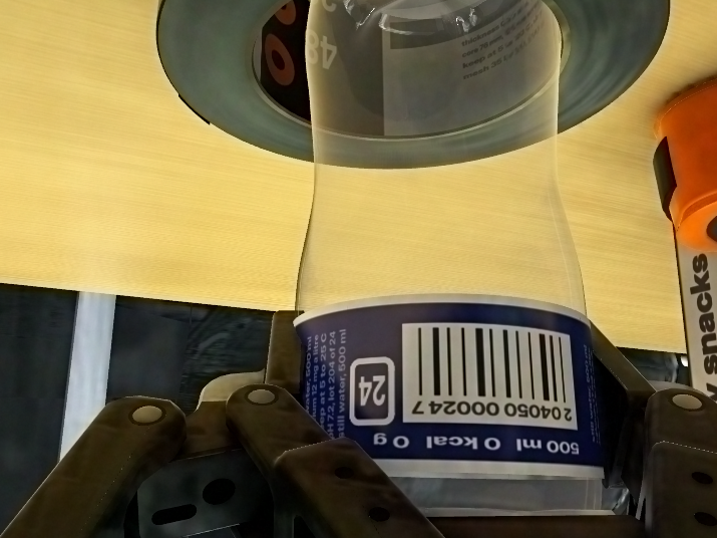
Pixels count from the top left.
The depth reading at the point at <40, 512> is 9.1 centimetres.
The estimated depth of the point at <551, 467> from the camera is 12.7 centimetres.
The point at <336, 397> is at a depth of 13.4 centimetres.
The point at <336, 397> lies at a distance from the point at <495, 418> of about 2.9 centimetres.
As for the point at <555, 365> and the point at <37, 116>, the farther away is the point at <37, 116>.
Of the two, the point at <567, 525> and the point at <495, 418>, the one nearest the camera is the point at <567, 525>.
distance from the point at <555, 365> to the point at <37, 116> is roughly 26.1 centimetres
